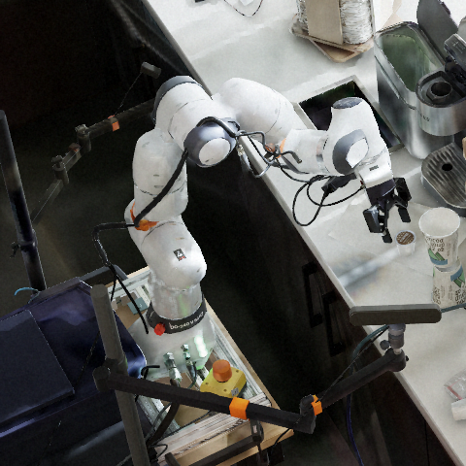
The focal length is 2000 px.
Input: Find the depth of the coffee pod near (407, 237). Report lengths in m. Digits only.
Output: 4.50
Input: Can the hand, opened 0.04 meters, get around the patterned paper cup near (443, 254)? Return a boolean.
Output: false
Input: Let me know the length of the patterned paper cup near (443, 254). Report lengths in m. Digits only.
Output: 0.13
